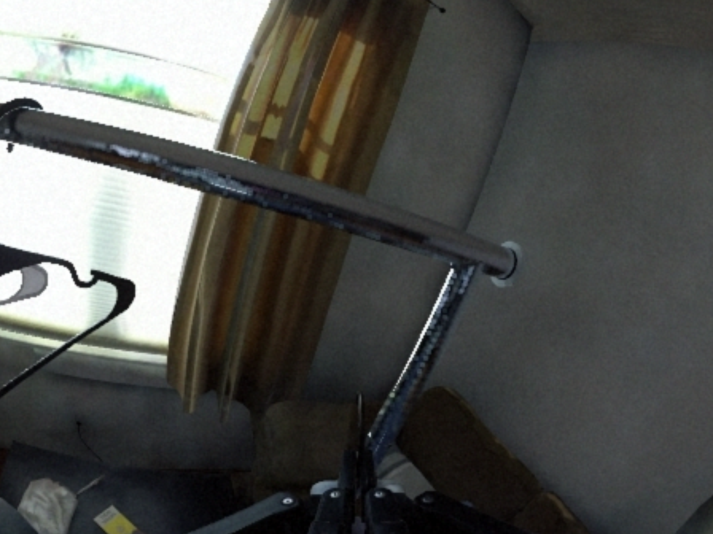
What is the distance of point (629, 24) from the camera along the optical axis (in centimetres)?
92.6

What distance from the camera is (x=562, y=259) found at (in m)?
1.275

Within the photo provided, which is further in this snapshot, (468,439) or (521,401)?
(521,401)

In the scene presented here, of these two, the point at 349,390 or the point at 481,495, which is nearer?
the point at 481,495

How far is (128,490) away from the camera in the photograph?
84.4cm

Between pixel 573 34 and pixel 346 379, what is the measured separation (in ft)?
7.113

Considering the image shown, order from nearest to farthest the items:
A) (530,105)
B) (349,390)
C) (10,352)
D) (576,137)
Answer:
(10,352)
(576,137)
(530,105)
(349,390)

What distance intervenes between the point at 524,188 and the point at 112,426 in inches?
87.42

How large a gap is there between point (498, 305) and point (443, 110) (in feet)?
3.045

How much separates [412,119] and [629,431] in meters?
1.484

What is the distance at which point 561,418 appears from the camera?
3.755 ft

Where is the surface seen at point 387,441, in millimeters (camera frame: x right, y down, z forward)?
(27, 155, 278)

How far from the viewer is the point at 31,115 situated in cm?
12.4

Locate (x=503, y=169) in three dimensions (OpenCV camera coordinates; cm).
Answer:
(75.1, -49.5, 159.6)

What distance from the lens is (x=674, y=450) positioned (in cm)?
71.0

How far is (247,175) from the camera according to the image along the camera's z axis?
6.86 inches

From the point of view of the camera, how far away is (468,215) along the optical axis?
1.728 meters

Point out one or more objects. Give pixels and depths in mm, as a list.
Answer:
- white hanger [34, 286]: 290 mm
- clothes rack [34, 123]: 125 mm
